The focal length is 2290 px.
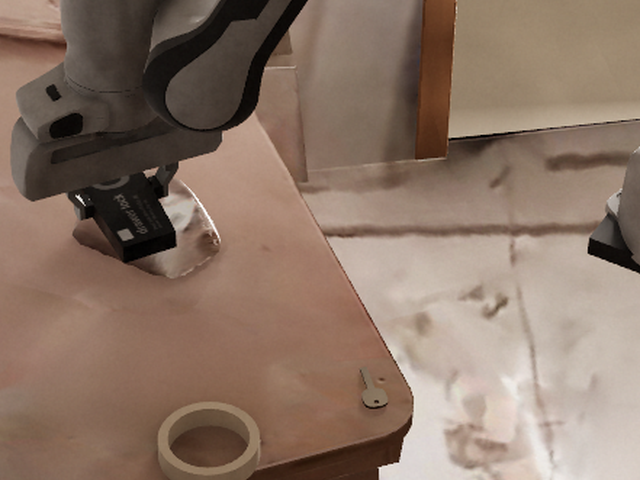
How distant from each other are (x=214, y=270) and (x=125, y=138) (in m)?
0.202

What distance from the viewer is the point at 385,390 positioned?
2138mm

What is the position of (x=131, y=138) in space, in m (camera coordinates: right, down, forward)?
(-0.175, -0.094, 2.126)

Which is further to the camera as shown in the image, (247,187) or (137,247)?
(247,187)

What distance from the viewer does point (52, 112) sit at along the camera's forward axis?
2058 millimetres

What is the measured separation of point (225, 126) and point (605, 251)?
0.488m

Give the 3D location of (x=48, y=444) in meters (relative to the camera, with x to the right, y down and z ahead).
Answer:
(-0.246, 0.186, 2.080)

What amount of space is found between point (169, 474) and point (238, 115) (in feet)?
1.094

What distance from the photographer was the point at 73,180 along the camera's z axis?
83.58 inches

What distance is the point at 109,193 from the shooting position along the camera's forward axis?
2182 millimetres

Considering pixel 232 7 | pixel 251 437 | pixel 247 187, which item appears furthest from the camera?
pixel 247 187

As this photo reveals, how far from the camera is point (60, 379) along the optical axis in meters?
2.144

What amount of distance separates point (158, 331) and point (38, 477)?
216 millimetres

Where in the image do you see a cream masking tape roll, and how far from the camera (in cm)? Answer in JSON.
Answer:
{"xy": [170, 429], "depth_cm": 206.7}

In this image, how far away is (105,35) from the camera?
200.9cm

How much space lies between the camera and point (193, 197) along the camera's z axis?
2283 mm

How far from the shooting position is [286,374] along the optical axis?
2152 mm

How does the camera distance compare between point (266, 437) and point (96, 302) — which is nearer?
point (266, 437)
